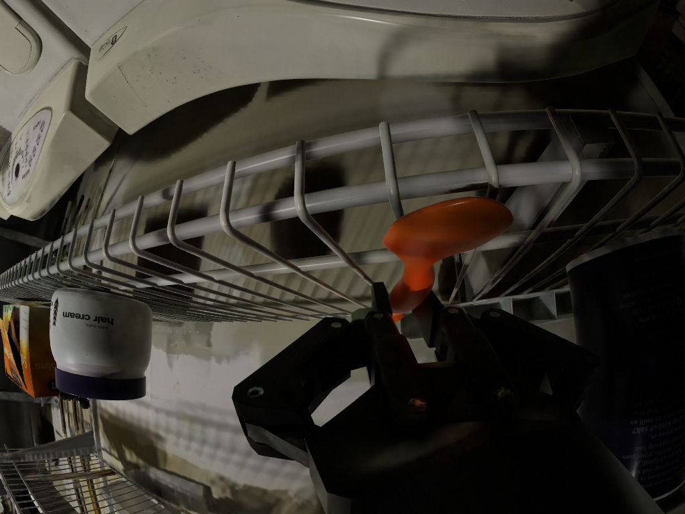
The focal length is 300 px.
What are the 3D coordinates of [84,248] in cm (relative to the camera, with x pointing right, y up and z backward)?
(-13.2, 0.4, -11.1)

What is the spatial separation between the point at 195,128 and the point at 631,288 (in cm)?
83.5

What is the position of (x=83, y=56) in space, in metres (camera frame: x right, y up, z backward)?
(-0.358, 0.277, -0.225)

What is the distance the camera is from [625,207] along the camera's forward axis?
30.6 centimetres

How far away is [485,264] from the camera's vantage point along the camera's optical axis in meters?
0.207

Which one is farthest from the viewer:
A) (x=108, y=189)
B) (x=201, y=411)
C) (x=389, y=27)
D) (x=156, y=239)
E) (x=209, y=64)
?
(x=108, y=189)

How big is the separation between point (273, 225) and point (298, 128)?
0.204m

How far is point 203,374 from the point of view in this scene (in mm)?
442

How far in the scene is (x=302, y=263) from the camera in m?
0.131

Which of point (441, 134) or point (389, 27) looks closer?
point (441, 134)

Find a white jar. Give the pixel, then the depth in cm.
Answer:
(80, 341), 15.0 cm

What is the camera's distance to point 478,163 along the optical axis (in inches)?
15.88

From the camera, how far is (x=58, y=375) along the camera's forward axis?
143mm

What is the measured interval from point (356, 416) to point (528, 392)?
0.055 m

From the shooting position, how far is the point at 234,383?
0.421m

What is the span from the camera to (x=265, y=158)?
0.087 meters

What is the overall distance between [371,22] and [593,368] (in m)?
0.231

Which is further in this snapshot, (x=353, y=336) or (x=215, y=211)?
(x=215, y=211)

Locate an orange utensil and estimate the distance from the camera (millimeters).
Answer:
(422,233), 72 millimeters
